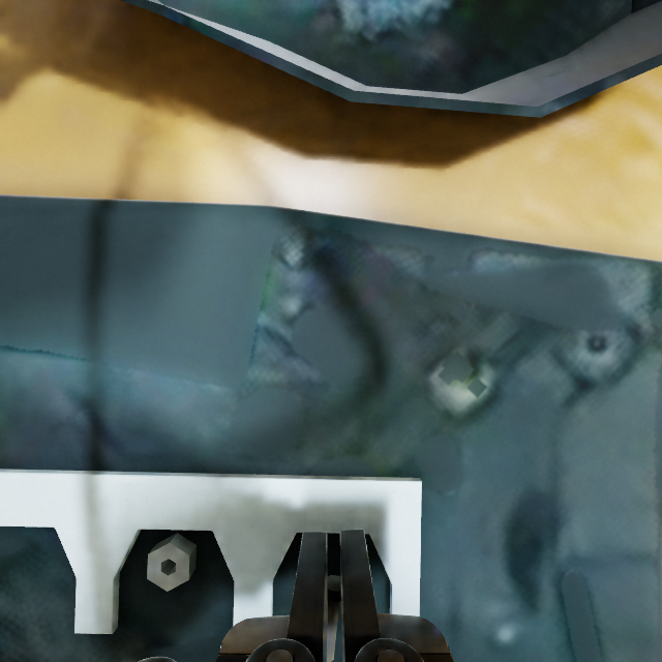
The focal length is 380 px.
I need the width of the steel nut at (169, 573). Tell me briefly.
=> 0.015 m
